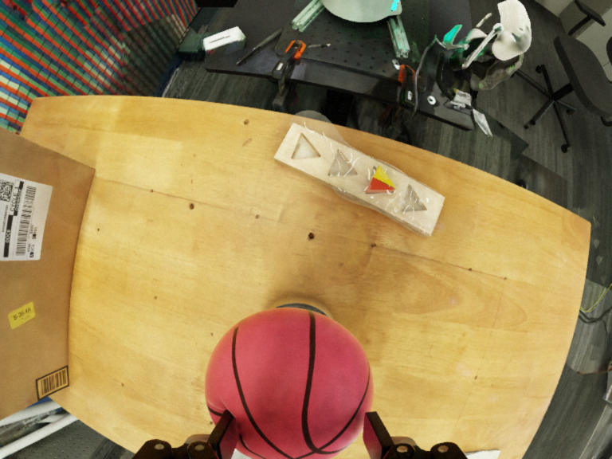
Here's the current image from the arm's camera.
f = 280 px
In terms of distance to the camera, between the wooden board at column 369, row 178 and the white block at column 215, row 48 the larger belongs to the white block.
Comparing how far the red ball at column 320, row 377 and point column 64, row 241 are from the camera, the farther is point column 64, row 241.
The distance from the camera to point column 165, row 266 is 33 centimeters.
As far as I can tell, point column 18, row 253 is 21 centimeters from the camera.
Point column 427, row 123 is at a depth of 120 centimeters.
As the crow flies, the wooden board at column 369, row 178 to the red ball at column 320, row 377 is 23 centimeters.
Point column 488, row 266 is at a depth of 33 centimeters.
Point column 80, row 313 appears at a camera distance of 33 centimeters.
